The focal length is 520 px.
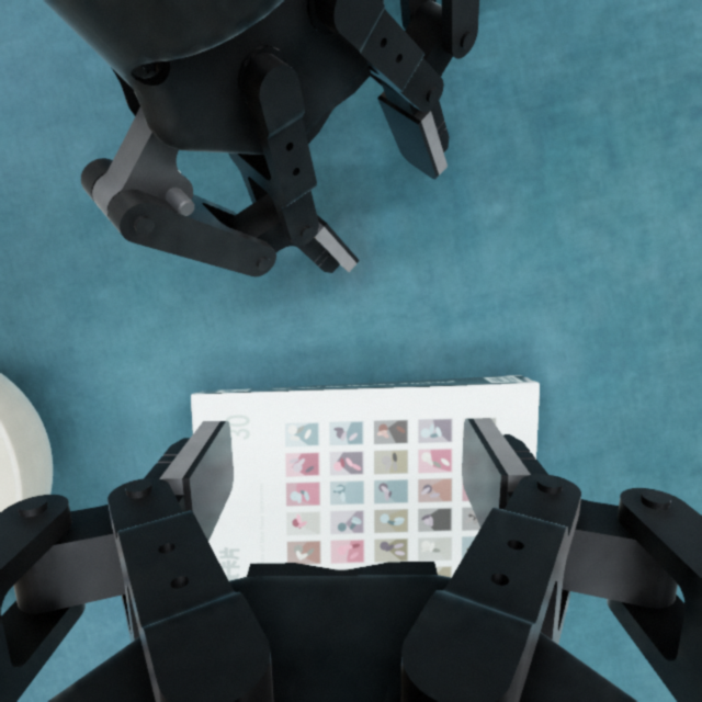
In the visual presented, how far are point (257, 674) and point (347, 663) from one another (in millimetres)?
16

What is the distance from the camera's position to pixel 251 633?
2.36 inches

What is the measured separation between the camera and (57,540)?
0.098m

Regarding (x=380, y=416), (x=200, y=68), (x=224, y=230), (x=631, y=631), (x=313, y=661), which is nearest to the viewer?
(x=313, y=661)

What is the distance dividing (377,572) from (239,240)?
4.44 inches

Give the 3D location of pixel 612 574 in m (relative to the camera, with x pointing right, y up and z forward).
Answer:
(0.051, -0.043, 0.100)

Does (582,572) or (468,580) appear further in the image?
(582,572)

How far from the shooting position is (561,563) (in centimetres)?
8.3

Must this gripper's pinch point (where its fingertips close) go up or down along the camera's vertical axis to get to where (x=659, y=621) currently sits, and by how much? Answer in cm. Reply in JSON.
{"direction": "down", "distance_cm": 2.1}

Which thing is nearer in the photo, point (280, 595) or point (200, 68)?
point (280, 595)

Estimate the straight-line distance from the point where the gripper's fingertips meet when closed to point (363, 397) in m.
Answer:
0.073

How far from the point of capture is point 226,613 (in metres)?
0.063

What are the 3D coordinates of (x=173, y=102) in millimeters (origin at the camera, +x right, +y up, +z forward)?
(-41, 58, 121)

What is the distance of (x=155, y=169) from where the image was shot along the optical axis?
0.136 metres

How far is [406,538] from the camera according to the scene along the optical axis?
22.8 centimetres

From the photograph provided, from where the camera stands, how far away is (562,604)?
0.331ft

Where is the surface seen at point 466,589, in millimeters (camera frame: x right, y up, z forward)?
(16, -32, 70)

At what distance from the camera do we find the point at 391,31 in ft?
0.464

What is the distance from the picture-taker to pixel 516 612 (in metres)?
0.066

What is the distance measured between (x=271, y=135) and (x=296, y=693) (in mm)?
124

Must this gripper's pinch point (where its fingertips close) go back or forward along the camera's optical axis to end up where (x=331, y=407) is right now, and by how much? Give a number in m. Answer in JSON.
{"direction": "forward", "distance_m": 0.072}

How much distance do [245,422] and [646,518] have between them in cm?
16.4

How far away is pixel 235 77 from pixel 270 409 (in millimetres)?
135

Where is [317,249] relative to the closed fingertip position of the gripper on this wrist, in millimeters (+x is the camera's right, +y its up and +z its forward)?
(-12, 68, 48)

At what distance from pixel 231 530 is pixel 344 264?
4.96 inches

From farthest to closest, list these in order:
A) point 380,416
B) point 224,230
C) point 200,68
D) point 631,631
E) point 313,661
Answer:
point 380,416 → point 224,230 → point 200,68 → point 631,631 → point 313,661

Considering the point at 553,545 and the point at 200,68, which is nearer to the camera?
the point at 553,545
